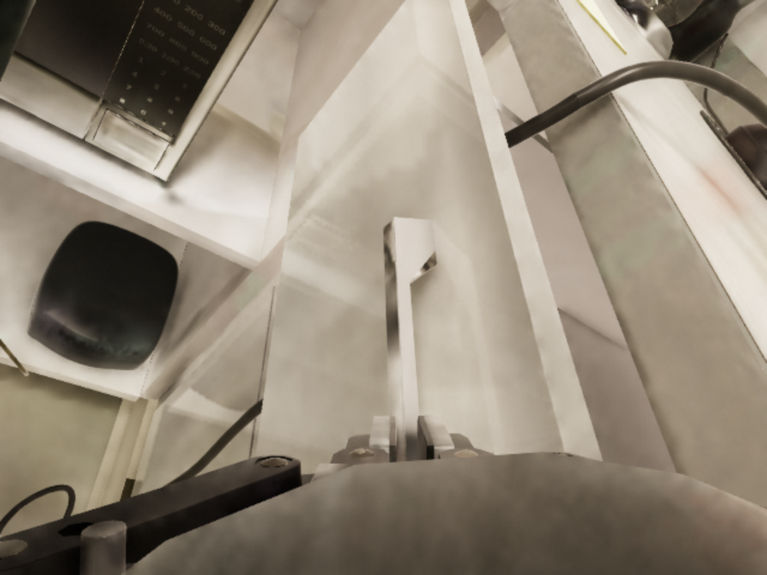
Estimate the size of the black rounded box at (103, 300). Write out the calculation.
True span ≈ 24.4 cm
Edges: (78, 364), (131, 231)
Span in pixels = √((131 - 78)² + (364 - 231)²) = 143 px
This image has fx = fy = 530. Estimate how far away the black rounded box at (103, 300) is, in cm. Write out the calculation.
Distance from the camera = focal length · true span / span in pixels = 530 · 24.4 / 143 = 90.4 cm
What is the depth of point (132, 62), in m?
0.485
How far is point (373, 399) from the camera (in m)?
0.219
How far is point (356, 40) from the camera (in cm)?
69.2
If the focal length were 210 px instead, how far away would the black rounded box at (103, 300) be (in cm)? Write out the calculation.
Distance from the camera = focal length · true span / span in pixels = 210 · 24.4 / 143 = 35.8 cm
